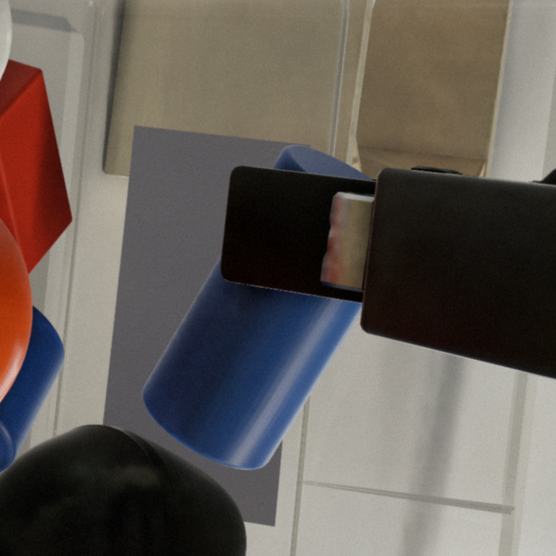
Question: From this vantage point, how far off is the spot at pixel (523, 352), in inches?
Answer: 11.1

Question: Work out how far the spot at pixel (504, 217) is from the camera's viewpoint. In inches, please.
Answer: 11.4

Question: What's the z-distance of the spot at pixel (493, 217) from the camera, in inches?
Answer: 11.4

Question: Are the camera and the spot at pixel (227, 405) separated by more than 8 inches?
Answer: Yes

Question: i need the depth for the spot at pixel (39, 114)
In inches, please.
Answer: 14.7

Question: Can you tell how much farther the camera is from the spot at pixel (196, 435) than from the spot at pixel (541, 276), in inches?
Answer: 3.6

